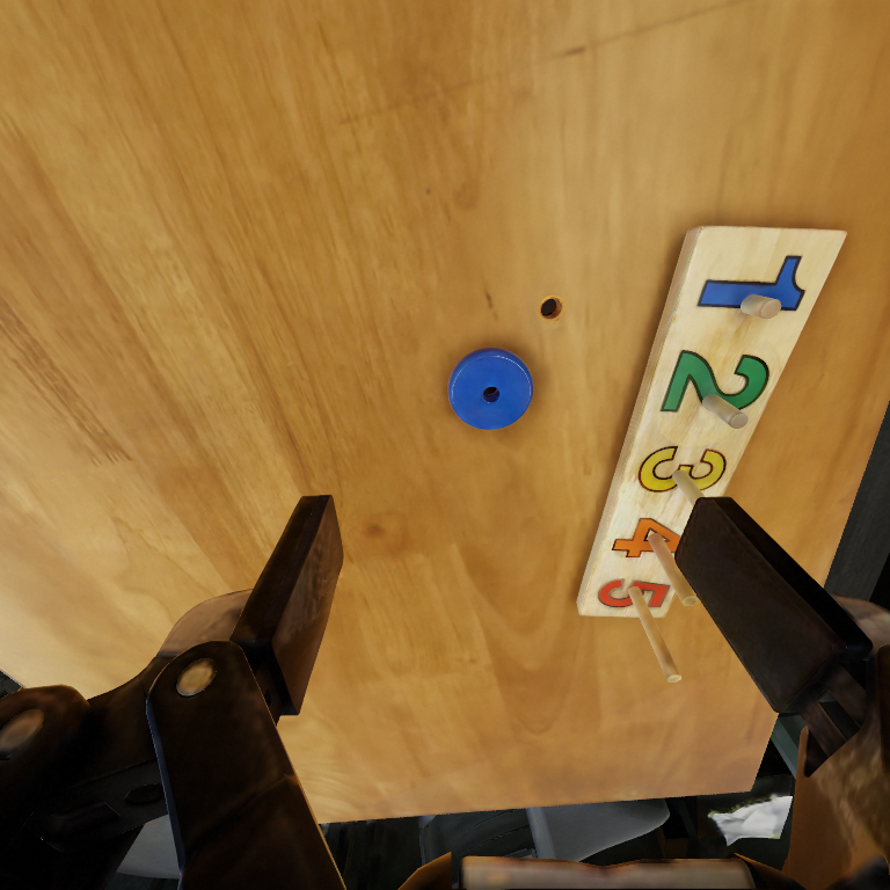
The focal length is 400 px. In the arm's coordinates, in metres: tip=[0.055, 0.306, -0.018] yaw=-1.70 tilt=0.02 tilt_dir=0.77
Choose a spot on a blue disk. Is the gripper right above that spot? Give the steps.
Blue disk: at (519, 380)
Going straight down, the gripper lands at: (484, 388)
Error right in the picture: about 0.015 m
Error up in the picture: about 0.004 m
Picture right, in the arm's axes = (cos(yaw), sin(yaw)) = (cos(-1.70), sin(-1.70)) = (-0.129, -0.992)
Picture up, in the arm's axes = (-sin(yaw), cos(yaw)) = (0.992, -0.129)
Move = error right * picture right + error up * picture up = 0.015 * (-0.129, -0.992) + 0.004 * (0.992, -0.129) = (0.002, -0.015) m
Target = tip + move = (0.055, 0.306) + (0.002, -0.015) = (0.057, 0.291) m
Distance to move = sqrt(0.002^2 + (-0.015)^2) = 0.015 m
Lined up (within 0.02 m)? 0.015 < 0.02, so yes
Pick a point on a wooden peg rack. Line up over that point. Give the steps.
Wooden peg rack: at (710, 394)
Going straight down, the gripper lands at: (484, 388)
Error right in the picture: about 0.098 m
Error up in the picture: about -0.001 m
Picture right, in the arm's axes = (cos(yaw), sin(yaw)) = (cos(-1.70), sin(-1.70)) = (-0.129, -0.992)
Picture up, in the arm's axes = (-sin(yaw), cos(yaw)) = (0.992, -0.129)
Move = error right * picture right + error up * picture up = 0.098 * (-0.129, -0.992) + (-0.001) * (0.992, -0.129) = (-0.014, -0.097) m
Target = tip + move = (0.055, 0.306) + (-0.014, -0.097) = (0.041, 0.209) m
Distance to move = sqrt((-0.014)^2 + (-0.097)^2) = 0.098 m
Lined up already (within 0.02 m)? 0.098 >= 0.02, so no
